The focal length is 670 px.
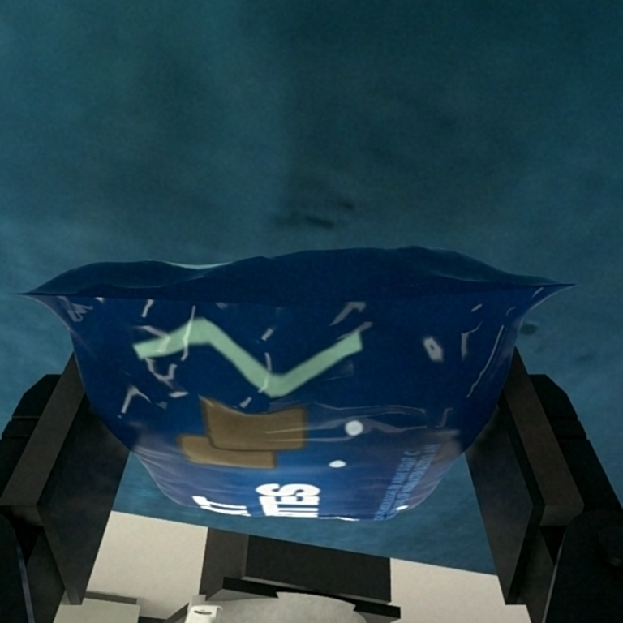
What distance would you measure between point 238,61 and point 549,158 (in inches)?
3.63

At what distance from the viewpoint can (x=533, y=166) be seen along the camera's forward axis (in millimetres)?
196

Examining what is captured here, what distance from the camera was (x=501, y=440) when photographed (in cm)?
10.0

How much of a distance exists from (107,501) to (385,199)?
5.19 inches

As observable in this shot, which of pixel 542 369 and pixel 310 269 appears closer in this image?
pixel 310 269

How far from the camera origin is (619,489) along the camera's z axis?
377mm

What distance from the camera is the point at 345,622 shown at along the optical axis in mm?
583

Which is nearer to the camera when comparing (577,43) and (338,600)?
(577,43)

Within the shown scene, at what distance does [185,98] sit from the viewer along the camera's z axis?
0.183 metres

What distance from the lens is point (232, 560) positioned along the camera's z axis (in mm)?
601

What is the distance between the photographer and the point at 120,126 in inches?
7.54

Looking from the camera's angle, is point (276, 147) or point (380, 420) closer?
point (380, 420)

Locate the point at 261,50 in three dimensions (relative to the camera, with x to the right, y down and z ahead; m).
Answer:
(-0.013, -0.066, 0.171)

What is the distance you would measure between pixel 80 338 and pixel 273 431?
31mm

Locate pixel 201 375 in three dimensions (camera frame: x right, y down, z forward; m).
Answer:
(-0.015, 0.009, 0.092)

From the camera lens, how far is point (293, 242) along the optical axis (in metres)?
0.227

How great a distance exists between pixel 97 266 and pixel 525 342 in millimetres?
210
